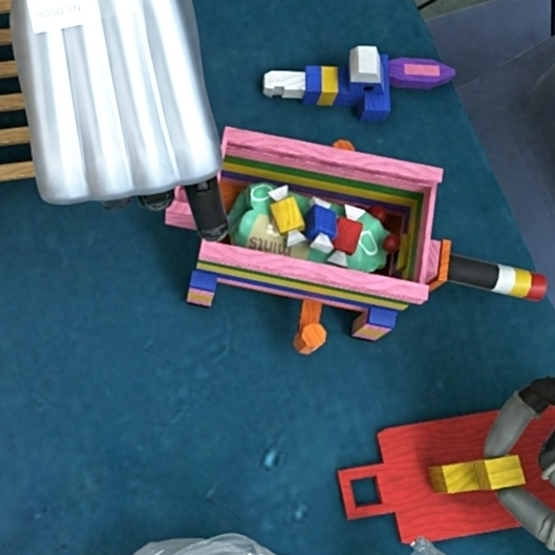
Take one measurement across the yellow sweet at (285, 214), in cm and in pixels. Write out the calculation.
Real size ≈ 3.7 cm
Edges: (276, 189), (297, 245)
Size in the image = sqrt((297 - 276)^2 + (245 - 189)^2) = 60 px
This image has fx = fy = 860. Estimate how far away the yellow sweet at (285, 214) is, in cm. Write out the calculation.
Distance = focal length * real size / size in the image = 860 * 3.7 / 60 = 53.0 cm
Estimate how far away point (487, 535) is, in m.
0.547
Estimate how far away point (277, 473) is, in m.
0.557
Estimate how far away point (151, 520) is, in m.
0.548
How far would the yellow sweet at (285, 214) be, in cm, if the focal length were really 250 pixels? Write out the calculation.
Distance = focal length * real size / size in the image = 250 * 3.7 / 60 = 15.4 cm
